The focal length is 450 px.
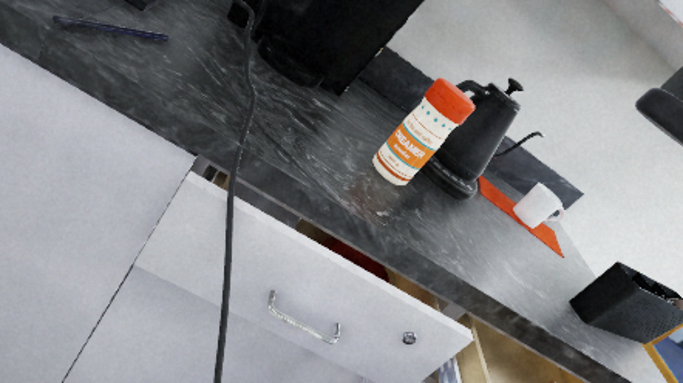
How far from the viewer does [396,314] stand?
612 millimetres

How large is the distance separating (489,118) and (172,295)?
62.5cm

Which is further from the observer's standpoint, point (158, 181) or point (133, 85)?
point (158, 181)

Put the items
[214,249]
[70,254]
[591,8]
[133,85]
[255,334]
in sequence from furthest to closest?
[591,8], [255,334], [70,254], [214,249], [133,85]

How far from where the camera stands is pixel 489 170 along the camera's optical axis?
1220mm

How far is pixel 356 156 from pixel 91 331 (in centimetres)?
50.6

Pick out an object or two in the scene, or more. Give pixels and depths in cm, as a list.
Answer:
- creamer bottle (391, 166): 71.7 cm
- white mug (536, 207): 101.5 cm
- black utensil holder (631, 298): 76.7 cm
- black electric kettle (481, 142): 85.6 cm

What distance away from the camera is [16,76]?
20.12 inches

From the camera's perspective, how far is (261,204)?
0.702 meters

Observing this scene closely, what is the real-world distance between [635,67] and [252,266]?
1037mm

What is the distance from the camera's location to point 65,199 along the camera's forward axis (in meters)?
0.595

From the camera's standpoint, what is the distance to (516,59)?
1081mm

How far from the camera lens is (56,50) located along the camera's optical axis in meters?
0.485

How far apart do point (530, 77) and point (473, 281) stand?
666 millimetres

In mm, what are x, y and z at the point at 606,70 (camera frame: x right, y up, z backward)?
(636, 291, -1088)

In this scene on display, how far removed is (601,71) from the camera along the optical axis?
1.090 m

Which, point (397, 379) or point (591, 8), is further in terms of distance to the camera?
point (591, 8)

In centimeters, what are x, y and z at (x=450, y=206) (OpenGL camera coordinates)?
(19.8, -2.7, -82.6)
